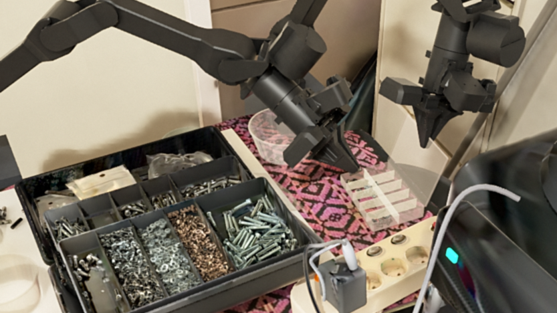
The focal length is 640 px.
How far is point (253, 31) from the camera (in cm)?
174.7
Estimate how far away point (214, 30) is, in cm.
94.4
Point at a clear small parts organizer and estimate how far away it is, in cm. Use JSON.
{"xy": [406, 192], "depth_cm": 106.2}
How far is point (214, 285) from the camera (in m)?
0.772
